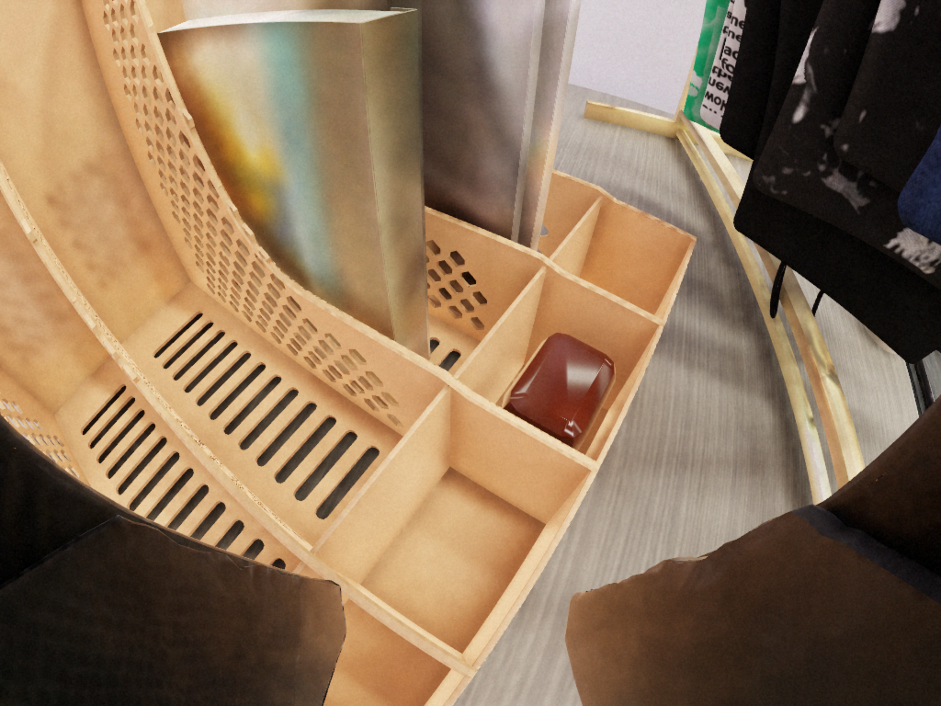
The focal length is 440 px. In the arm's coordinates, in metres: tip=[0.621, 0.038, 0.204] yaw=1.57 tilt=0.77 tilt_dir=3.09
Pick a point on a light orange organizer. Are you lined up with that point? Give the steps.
Light orange organizer: pixel (439, 583)
Going straight down, the gripper lands at: (455, 611)
Gap right in the image: about -0.008 m
Gap up in the image: about 0.015 m
Image right, in the arm's axes = (cos(yaw), sin(yaw)) = (cos(1.57), sin(1.57)) = (0.001, 1.000)
Image up, in the arm's axes = (-sin(yaw), cos(yaw)) = (-1.000, 0.001)
Move = gap right * image right + gap up * image up = -0.008 * (0.001, 1.000) + 0.015 * (-1.000, 0.001) = (-0.015, -0.008) m
New position = tip + move = (0.621, 0.038) + (-0.015, -0.008) = (0.606, 0.030) m
Length of the move = sqrt((-0.015)^2 + (-0.008)^2) = 0.017 m
Lined up (within 0.02 m)? 0.017 < 0.02, so yes
